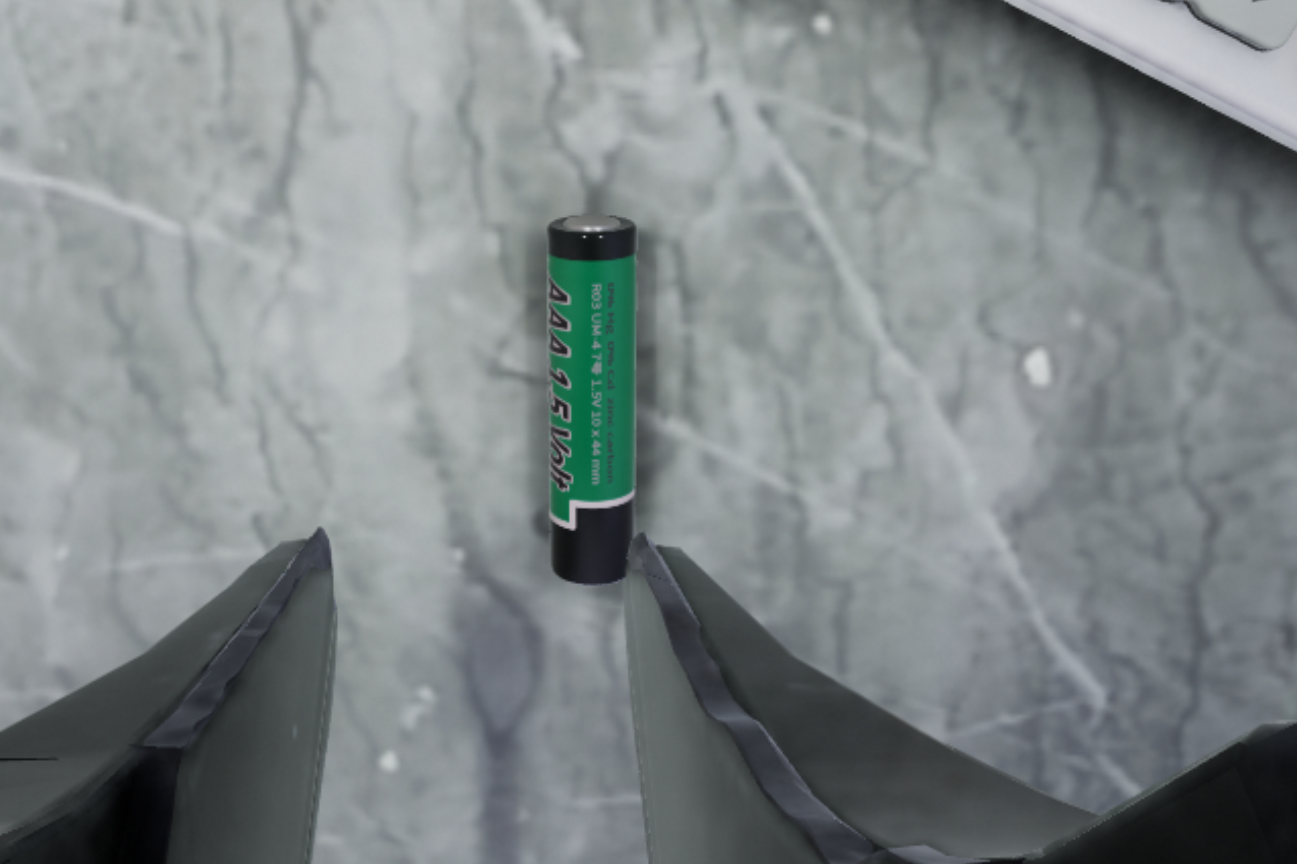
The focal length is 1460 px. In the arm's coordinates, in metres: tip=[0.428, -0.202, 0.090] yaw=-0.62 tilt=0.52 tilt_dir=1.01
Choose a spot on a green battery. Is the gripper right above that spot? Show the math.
Green battery: at (596, 478)
Spot straight below the gripper: (491, 393)
Error right in the picture ≈ 0.013 m
Error up in the picture ≈ -0.007 m
Picture right, in the arm's axes = (cos(yaw), sin(yaw)) = (cos(-0.62), sin(-0.62)) = (0.814, -0.581)
Picture up, in the arm's axes = (-sin(yaw), cos(yaw)) = (0.581, 0.814)
Move = error right × picture right + error up × picture up = 0.013 × (0.814, -0.581) + (-0.007) × (0.581, 0.814) = (0.007, -0.013) m
Goal = tip + move = (0.428, -0.202) + (0.007, -0.013) = (0.435, -0.215) m
Length of the move = √(0.007² + (-0.013)²) = 0.015 m
Lined up (within 0.02 m)? 0.015 < 0.02, so yes
